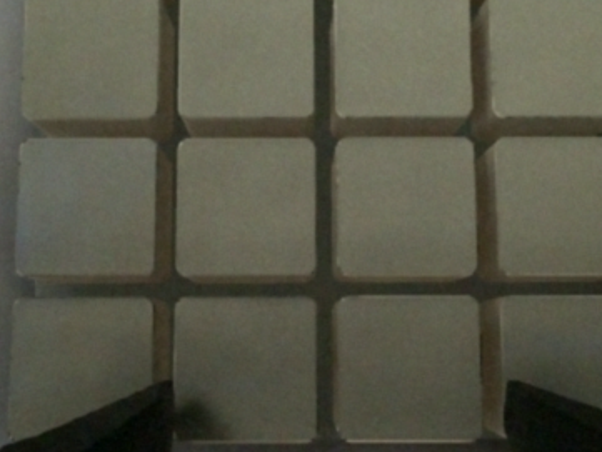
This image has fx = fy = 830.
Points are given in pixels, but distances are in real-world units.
Question: Please estimate how far the spot at x=147, y=34 lies from the spot at x=264, y=234. Answer in a sentence.
Answer: Taking depth into account, the spot at x=147, y=34 and the spot at x=264, y=234 are 4.8 centimetres apart.

Question: What's the distance to the spot at x=19, y=359 from the camera position? Answer in a sentence.
Answer: The spot at x=19, y=359 has a depth from the camera of 16.2 centimetres.

Question: How far apart, point to point, are the spot at x=270, y=84 and the spot at x=512, y=107? Answer in a sentence.
Answer: Measured in 3D, the distance from the spot at x=270, y=84 to the spot at x=512, y=107 is 4.9 centimetres.

Question: What's the distance to the spot at x=402, y=72 from the camera position? Answer in a sentence.
Answer: The camera depth at the spot at x=402, y=72 is 17.0 centimetres.

Question: Can you tell how far the spot at x=512, y=107 is from the camera? Answer in a sentence.
Answer: The z-distance from the camera to the spot at x=512, y=107 is 16.9 centimetres.

Question: Estimate the distance from the camera to the spot at x=149, y=50. Answer in a sentence.
Answer: The camera's distance to the spot at x=149, y=50 comes out to 17.0 centimetres.

